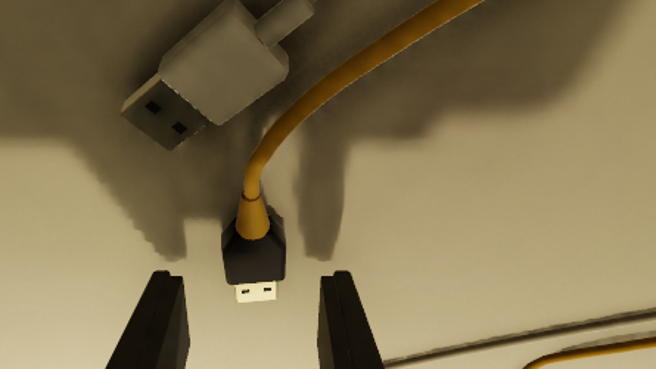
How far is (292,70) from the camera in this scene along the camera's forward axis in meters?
0.08

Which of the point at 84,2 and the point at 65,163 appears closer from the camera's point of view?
the point at 84,2

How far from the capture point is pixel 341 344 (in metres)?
0.09

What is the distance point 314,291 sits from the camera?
5.36 inches

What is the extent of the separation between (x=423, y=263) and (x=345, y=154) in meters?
0.05

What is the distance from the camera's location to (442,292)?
0.466 ft

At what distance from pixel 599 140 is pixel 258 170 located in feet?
0.23

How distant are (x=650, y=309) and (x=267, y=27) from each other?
163 mm

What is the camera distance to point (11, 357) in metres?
0.16

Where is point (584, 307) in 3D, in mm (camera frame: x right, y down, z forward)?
(84, 40, 156)

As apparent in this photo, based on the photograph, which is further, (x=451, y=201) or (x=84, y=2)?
(x=451, y=201)

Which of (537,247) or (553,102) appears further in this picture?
(537,247)

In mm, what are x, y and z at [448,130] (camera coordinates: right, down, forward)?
(24, -11, 92)

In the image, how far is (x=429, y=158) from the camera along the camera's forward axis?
9.8 cm

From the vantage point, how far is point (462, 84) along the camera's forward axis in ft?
0.28

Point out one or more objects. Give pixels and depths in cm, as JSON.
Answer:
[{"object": "white lead plug", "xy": [185, 81], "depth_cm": 6.9}, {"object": "yellow cable", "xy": [447, 3], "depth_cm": 6.3}, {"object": "white cable", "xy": [535, 337], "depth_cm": 16.5}, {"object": "black usb plug", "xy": [260, 263], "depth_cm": 10.8}]

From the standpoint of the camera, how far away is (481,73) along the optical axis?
8.3cm

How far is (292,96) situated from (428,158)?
34mm
